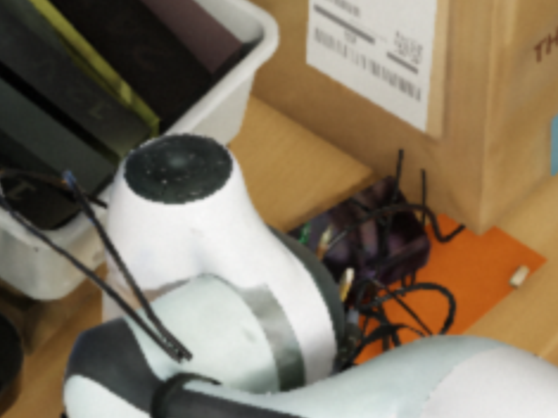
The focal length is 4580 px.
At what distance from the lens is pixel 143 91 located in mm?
3263

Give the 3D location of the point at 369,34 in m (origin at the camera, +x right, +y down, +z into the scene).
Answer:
(0.065, -0.126, 3.311)

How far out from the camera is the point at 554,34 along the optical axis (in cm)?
329.2

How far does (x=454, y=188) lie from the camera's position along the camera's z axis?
336.1 cm

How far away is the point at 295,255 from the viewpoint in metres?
2.833

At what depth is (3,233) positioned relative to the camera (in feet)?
10.547

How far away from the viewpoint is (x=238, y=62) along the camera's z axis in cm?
335.2

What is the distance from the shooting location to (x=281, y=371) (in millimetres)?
2804

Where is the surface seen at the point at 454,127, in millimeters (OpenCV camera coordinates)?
(127, -59, 3313)

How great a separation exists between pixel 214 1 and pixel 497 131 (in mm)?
228

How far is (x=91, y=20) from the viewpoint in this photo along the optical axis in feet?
10.788

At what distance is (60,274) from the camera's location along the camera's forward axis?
127.15 inches

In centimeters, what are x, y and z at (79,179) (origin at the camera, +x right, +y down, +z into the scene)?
(-14.0, -2.1, 321.3)
